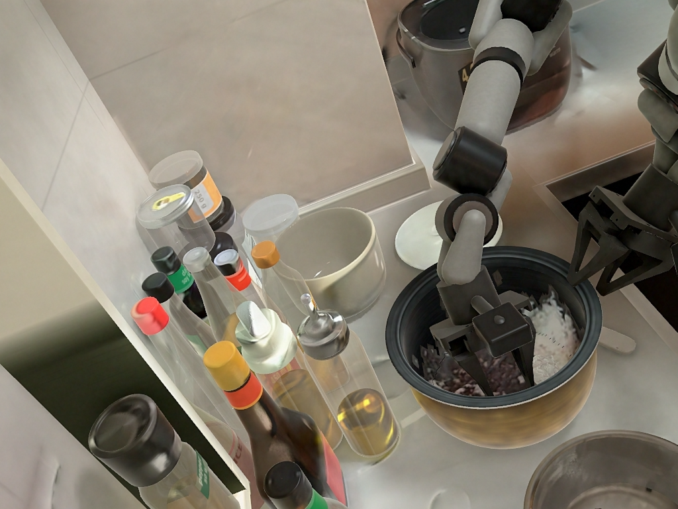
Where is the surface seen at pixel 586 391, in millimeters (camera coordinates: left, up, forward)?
(-263, -145, 665)

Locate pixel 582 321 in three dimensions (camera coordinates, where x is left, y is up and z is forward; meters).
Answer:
(-0.283, -0.077, 0.729)

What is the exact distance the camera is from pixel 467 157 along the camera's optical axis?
2.080 ft

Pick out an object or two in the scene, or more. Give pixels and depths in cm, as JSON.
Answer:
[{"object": "glass oil dispenser bottle", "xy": [345, 384], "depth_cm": 67.1}, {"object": "pepper grinder", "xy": [129, 419], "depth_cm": 49.3}]

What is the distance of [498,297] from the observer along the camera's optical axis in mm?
666

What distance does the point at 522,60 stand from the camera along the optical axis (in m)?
0.743

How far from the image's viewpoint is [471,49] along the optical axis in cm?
106.8

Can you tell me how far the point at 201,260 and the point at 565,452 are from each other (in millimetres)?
417

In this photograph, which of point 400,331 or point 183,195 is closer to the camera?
point 400,331

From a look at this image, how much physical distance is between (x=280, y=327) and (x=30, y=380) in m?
0.254

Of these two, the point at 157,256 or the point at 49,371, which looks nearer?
the point at 49,371

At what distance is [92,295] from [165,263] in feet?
1.016

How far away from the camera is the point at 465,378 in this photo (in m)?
0.790

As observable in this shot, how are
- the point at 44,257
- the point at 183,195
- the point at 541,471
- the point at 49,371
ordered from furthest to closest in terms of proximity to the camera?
the point at 183,195 > the point at 541,471 > the point at 49,371 > the point at 44,257

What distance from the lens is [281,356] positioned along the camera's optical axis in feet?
2.203

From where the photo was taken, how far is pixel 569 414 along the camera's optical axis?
0.658m

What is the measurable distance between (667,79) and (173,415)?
487mm

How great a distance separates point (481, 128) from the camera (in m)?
0.666
